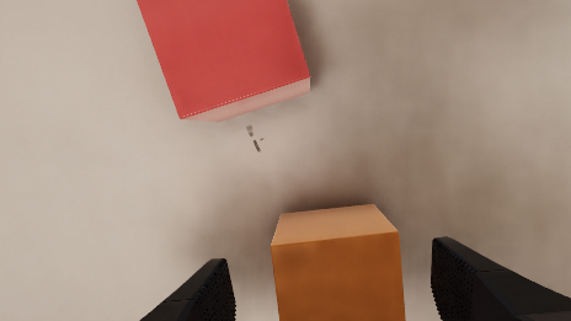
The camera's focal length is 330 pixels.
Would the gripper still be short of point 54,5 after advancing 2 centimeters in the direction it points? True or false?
true
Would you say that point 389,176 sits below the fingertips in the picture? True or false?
false
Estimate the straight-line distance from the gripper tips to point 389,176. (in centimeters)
approximately 4.5 centimeters
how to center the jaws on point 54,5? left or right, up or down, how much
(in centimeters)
left by 10.6 centimeters; up by 9.1 centimeters
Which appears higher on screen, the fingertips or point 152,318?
the fingertips
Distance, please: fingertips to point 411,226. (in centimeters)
approximately 4.3 centimeters
